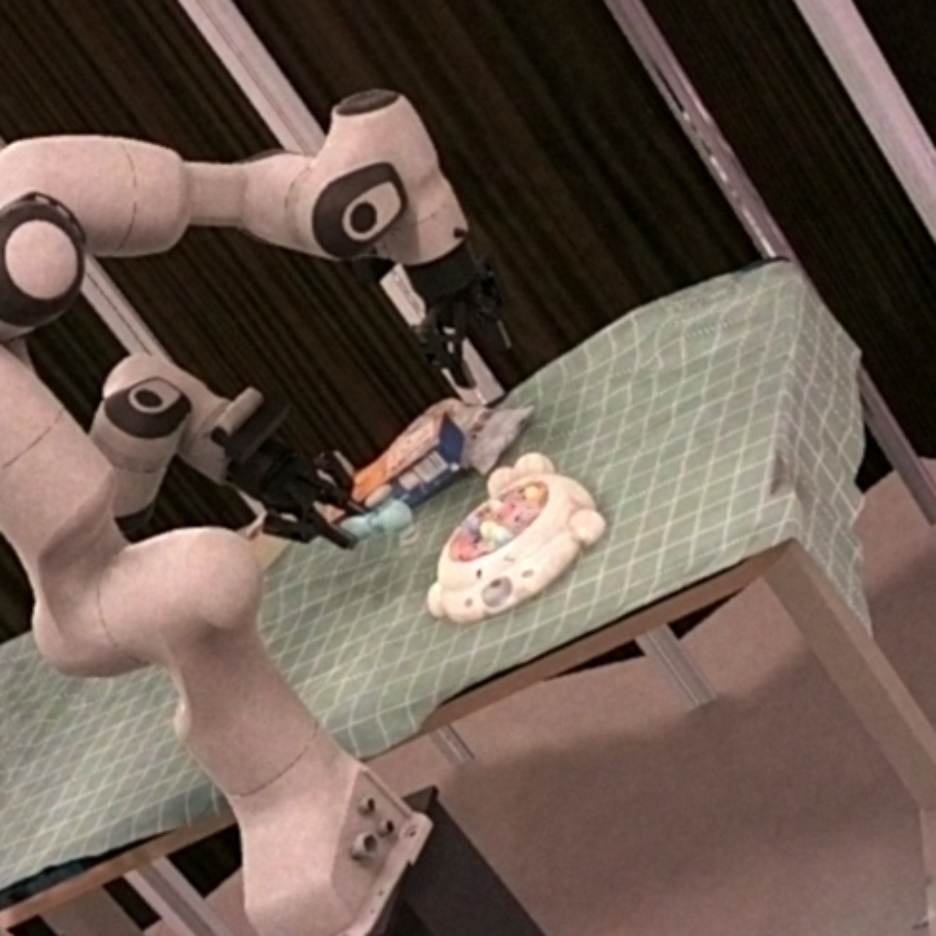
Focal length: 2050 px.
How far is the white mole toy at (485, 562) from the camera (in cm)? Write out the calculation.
Actual size ≈ 21.9 cm
Endpoints: (432, 614), (572, 480)
Apparent size = √((572 - 432)² + (614 - 480)²) = 194 px
Depth = focal length · actual size / apparent size = 2050 · 21.9 / 194 = 231.4 cm
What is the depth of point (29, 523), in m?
1.78
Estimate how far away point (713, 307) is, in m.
2.63
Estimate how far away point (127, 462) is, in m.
2.30
